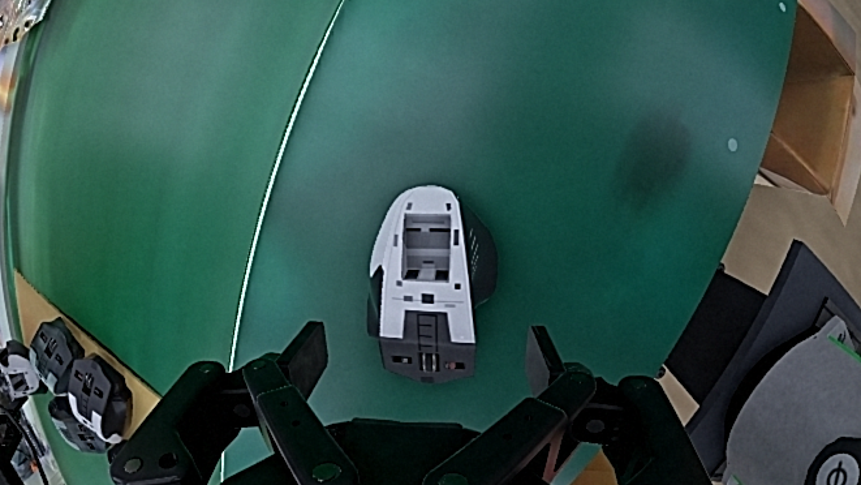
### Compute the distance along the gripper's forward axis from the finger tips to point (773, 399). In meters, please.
about 0.011 meters

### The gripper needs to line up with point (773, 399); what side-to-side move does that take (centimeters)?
25.6 centimeters to the right

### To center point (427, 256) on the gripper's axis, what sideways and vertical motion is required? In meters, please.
0.002 meters to the left, 0.025 meters up

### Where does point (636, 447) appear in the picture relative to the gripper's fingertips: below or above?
below

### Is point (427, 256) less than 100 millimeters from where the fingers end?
yes

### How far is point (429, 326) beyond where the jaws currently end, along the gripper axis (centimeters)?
about 1.6 centimeters

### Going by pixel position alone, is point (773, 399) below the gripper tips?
yes

